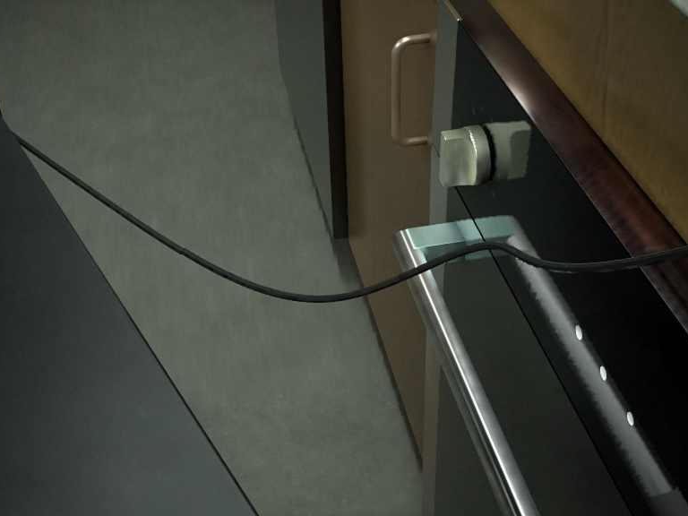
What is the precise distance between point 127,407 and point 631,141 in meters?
0.278

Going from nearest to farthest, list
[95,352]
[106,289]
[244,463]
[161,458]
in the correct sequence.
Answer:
[161,458]
[95,352]
[106,289]
[244,463]

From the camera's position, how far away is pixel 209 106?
2.061m

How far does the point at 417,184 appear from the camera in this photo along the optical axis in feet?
3.097

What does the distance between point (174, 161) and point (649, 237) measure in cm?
154.1

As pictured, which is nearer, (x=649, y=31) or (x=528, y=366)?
(x=649, y=31)

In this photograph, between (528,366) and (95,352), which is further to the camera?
(528,366)

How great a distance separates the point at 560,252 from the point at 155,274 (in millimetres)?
1186

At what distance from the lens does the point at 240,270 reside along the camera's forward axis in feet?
5.269

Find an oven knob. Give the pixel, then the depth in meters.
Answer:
(459,161), 0.600 meters

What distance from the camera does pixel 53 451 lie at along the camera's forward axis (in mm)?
340

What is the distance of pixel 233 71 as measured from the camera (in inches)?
86.12

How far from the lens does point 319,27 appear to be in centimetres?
128.8

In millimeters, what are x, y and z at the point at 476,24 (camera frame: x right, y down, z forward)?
(85, -151, 617)

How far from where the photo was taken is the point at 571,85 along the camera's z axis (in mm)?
537

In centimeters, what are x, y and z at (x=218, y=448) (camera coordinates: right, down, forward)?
(-17.4, 26.3, 130.1)

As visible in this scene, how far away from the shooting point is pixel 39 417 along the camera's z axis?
35.3 centimetres

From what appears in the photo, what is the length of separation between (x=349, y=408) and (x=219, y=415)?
0.188 meters
